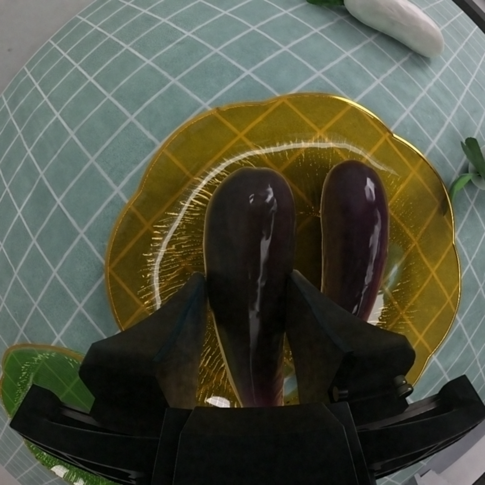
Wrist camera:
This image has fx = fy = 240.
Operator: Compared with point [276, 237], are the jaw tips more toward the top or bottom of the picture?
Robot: Bottom.
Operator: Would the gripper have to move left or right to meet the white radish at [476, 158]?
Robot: Right.
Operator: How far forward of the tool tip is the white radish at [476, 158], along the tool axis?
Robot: 38mm.
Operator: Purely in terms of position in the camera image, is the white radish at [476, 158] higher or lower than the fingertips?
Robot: Higher.
